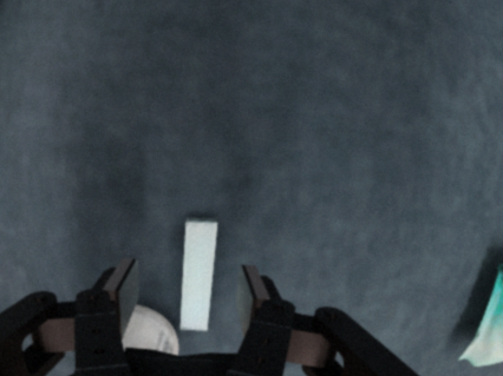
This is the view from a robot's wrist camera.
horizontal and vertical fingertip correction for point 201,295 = right: 6 mm, then down: 30 mm
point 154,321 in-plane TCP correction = left: 24 mm, then down: 46 mm
